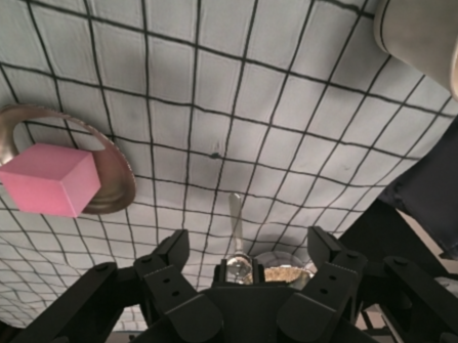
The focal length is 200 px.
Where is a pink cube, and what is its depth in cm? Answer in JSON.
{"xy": [63, 181], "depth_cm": 17.7}
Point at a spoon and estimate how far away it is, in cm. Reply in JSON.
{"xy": [242, 262], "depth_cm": 24.0}
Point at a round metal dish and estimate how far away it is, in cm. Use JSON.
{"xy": [113, 164], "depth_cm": 22.3}
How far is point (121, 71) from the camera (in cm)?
16.4
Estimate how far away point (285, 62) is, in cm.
16.3
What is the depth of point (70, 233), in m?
0.305
